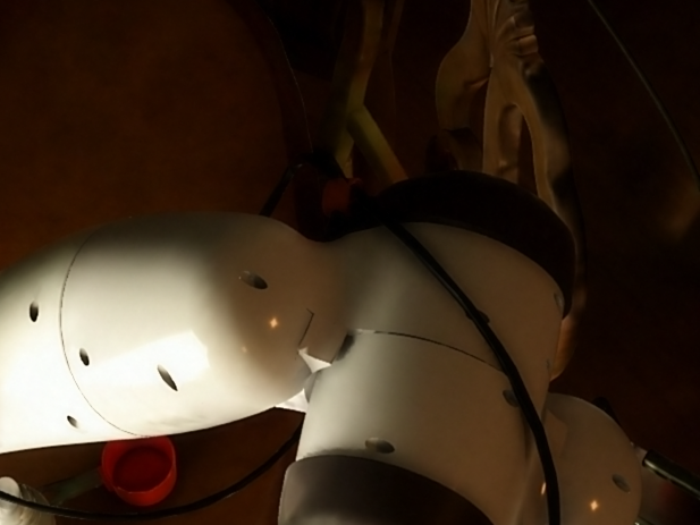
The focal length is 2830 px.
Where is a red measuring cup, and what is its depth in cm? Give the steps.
Position in the image: (119, 472)
Endpoints: (60, 479), (175, 468)
Size in the image = sqrt((175 - 60)**2 + (479 - 468)**2) = 116 px
True size ~ 8.6 cm
Distance from the camera = focal length * true size / size in the image = 2830 * 8.6 / 116 = 209.8 cm
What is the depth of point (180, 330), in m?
1.328
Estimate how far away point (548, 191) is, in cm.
198.3
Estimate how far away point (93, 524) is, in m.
2.112
